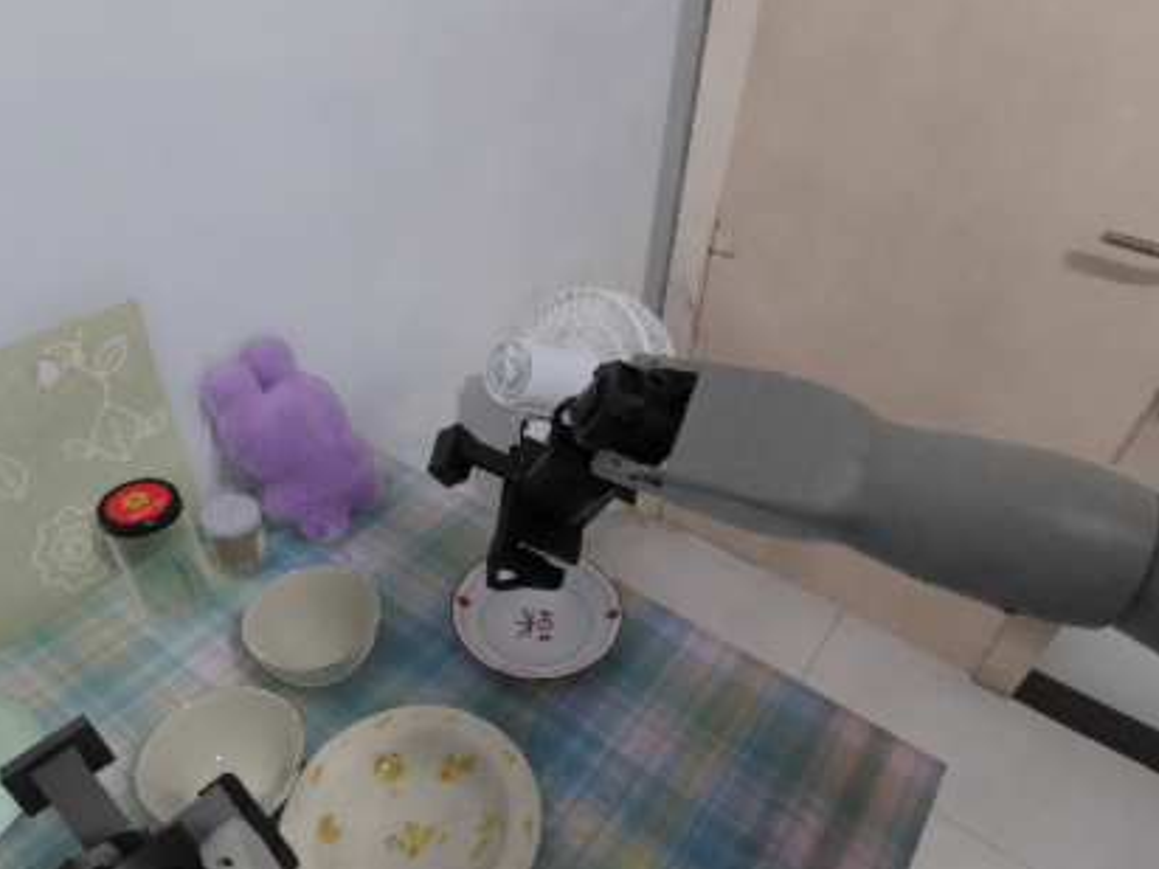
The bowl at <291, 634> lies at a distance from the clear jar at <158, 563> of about 14 cm.
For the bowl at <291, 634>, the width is 13 cm.
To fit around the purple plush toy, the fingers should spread 13 cm.
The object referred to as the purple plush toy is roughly 22 cm long.
